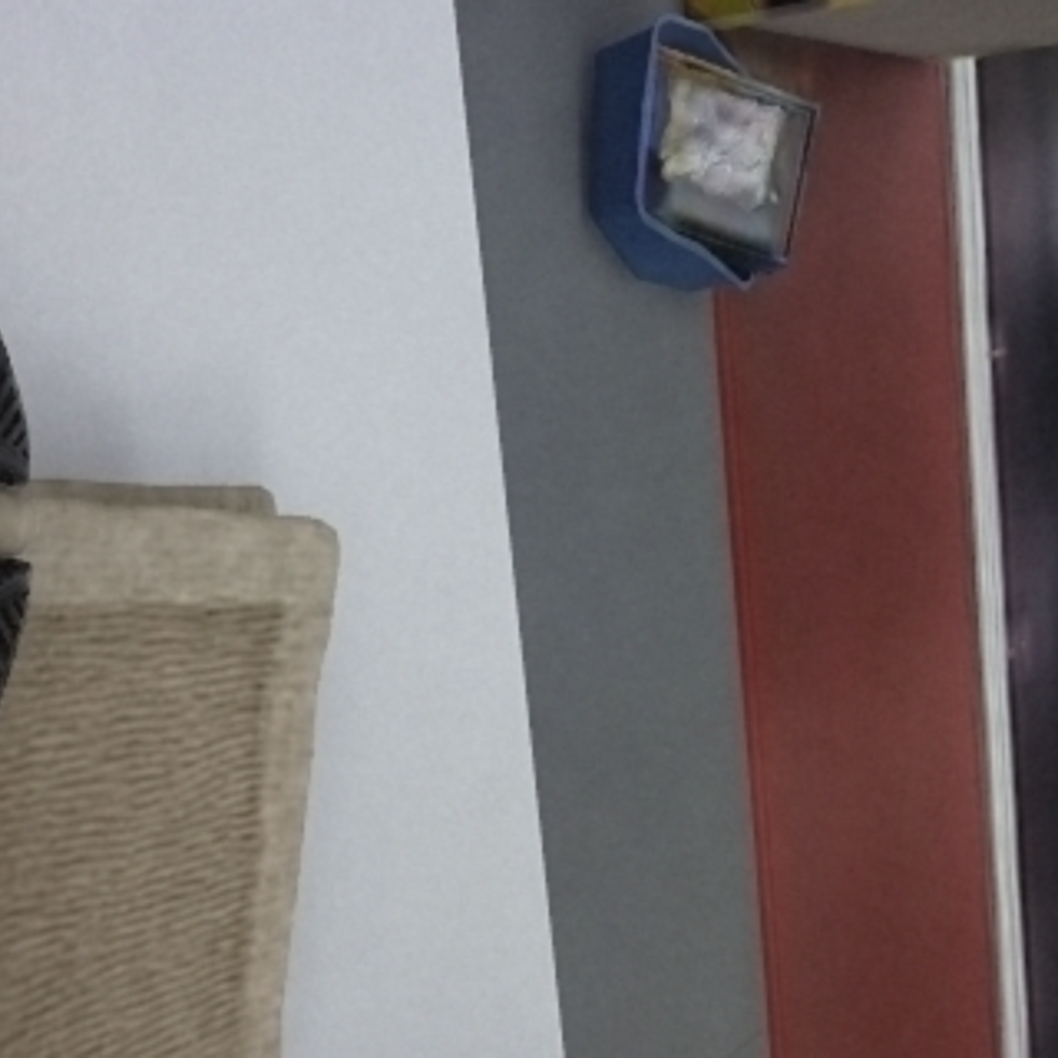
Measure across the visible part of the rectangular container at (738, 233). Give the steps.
True size ≈ 19.8 cm
Opposite edges: (705, 247), (739, 73)
Size in pixels = sqrt((739 - 705)^2 + (247 - 73)^2) = 177 px
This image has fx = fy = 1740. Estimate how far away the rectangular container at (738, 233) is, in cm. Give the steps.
Depth = focal length * true size / size in pixels = 1740 * 19.8 / 177 = 194.6 cm
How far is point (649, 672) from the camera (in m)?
1.97
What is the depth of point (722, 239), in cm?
192.5
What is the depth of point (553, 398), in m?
1.81
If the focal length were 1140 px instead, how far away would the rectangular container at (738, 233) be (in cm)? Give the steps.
Depth = focal length * true size / size in pixels = 1140 * 19.8 / 177 = 127.5 cm
